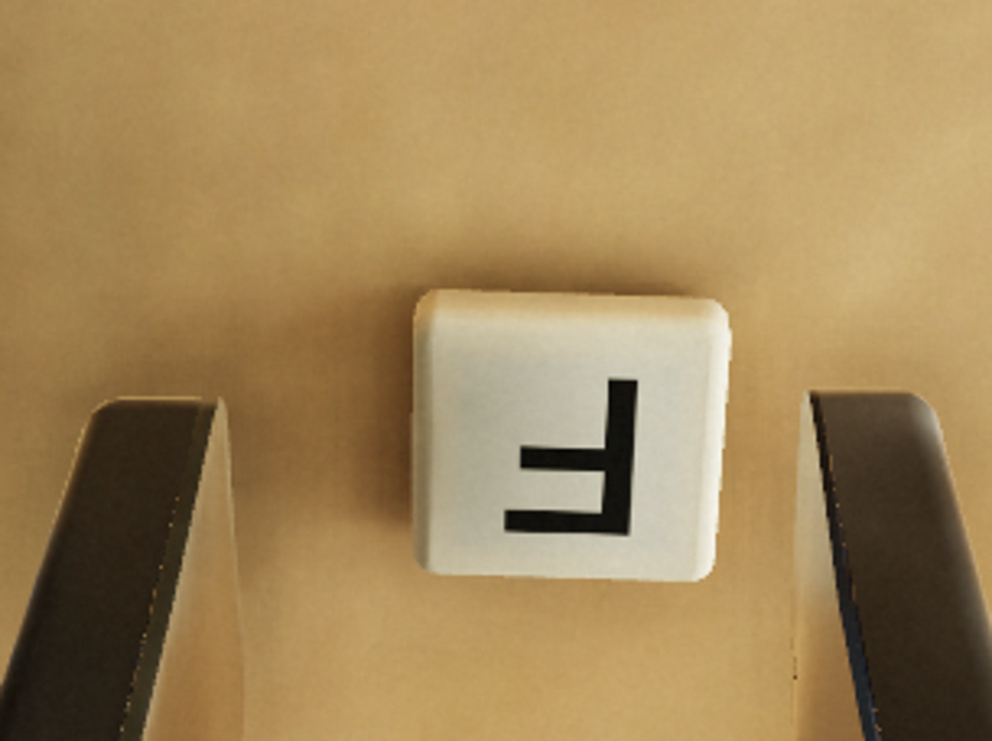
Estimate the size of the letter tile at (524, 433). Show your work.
True size ≈ 1.8 cm
Edge pixels: (413, 430), (721, 440)
Apparent size = √((721 - 413)² + (440 - 430)²) = 308 px
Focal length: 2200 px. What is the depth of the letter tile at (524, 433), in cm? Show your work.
Distance from the camera = focal length × true size / apparent size = 2200 × 1.8 / 308 = 12.9 cm
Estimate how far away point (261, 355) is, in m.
0.14
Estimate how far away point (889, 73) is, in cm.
12.7
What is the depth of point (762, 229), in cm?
13.1
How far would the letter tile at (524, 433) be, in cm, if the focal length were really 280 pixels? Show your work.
Distance from the camera = focal length × true size / apparent size = 280 × 1.8 / 308 = 1.6 cm
